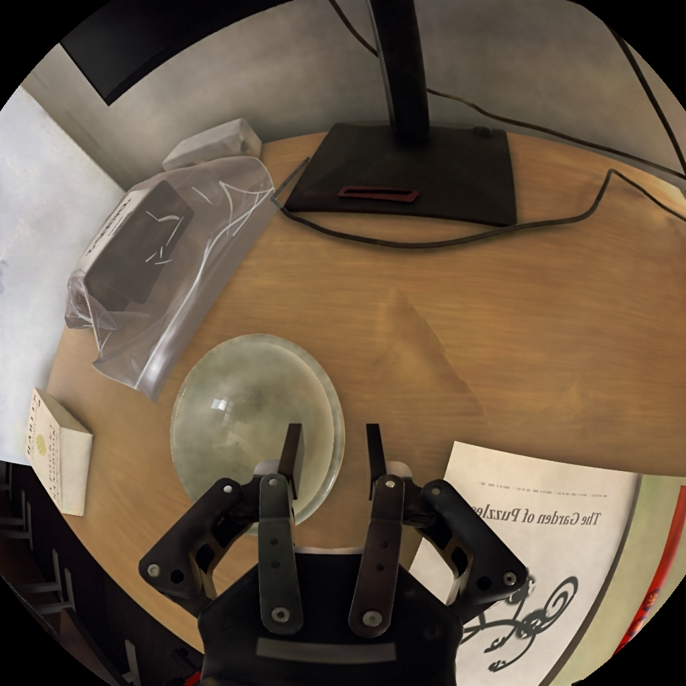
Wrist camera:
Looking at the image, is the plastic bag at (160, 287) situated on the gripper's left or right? left
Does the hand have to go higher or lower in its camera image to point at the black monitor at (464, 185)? up
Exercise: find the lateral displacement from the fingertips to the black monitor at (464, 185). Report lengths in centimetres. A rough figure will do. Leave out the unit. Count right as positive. 13
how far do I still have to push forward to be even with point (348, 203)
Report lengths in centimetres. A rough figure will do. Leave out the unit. 20
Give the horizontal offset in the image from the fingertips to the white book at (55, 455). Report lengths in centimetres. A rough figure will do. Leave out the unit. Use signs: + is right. -39
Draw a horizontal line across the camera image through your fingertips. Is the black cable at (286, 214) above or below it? above
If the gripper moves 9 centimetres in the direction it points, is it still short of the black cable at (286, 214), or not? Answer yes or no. yes
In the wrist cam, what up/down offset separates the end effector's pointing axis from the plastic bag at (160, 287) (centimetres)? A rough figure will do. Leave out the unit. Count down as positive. -6
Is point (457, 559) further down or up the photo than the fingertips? down
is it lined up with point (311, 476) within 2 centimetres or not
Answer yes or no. no
